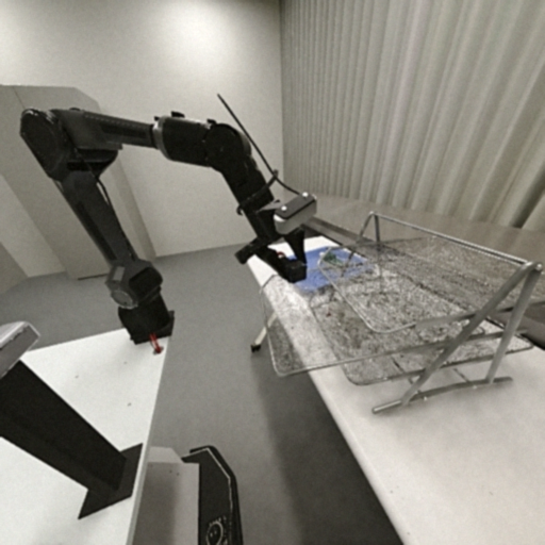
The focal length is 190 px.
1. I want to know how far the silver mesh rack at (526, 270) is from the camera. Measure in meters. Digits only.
0.208
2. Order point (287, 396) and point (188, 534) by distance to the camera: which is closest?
point (188, 534)
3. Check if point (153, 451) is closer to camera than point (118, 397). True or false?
false
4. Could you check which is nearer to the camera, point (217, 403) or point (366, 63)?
point (217, 403)
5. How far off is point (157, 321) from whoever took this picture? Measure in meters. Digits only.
0.472
